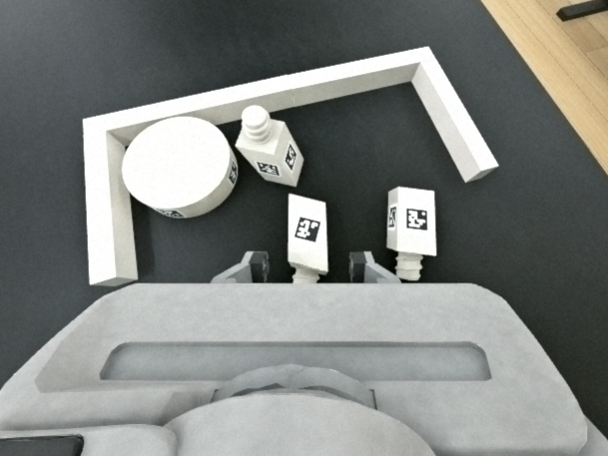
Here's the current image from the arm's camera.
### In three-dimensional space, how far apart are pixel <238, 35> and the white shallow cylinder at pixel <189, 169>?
approx 21.9 cm

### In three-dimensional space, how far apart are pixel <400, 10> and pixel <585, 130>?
approx 143.7 cm

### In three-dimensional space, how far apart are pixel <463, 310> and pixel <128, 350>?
approx 14.3 cm

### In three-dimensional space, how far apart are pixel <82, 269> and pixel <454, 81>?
approx 46.2 cm

